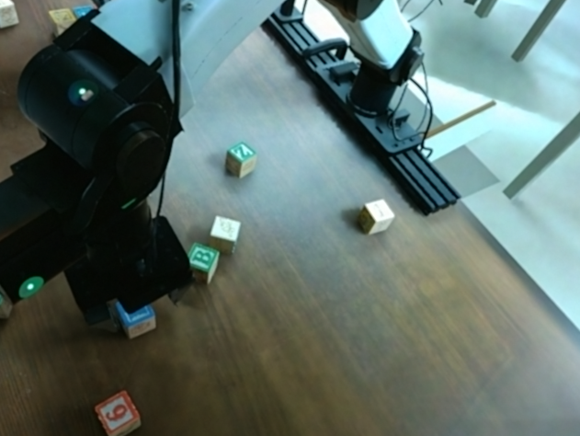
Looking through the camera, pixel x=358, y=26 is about 49 cm away.
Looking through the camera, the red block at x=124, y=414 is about 40 cm away.
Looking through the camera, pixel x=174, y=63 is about 26 cm away.
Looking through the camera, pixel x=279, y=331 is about 51 cm away.
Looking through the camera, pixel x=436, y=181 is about 69 cm away.
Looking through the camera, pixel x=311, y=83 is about 80 cm away.
